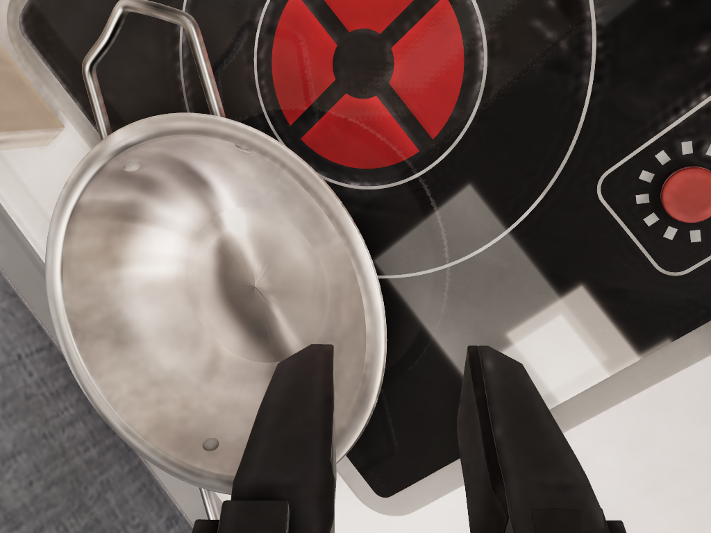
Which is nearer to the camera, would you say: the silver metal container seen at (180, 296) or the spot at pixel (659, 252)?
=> The spot at pixel (659, 252).
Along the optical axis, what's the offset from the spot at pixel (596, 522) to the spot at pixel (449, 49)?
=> 5.2 cm.
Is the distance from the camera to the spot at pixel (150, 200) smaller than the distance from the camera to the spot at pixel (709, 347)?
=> No.
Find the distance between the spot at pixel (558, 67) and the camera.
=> 14.3 cm.
